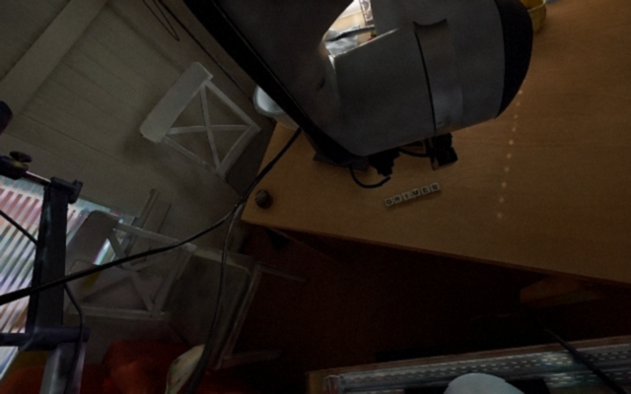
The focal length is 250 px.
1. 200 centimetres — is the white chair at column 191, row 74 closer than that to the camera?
Yes
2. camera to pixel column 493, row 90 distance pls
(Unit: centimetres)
16.9 centimetres
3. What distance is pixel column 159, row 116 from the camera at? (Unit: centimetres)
107.4 centimetres
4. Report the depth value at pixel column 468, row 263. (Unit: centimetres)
109.8 centimetres
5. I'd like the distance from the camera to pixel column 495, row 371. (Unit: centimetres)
37.3 centimetres
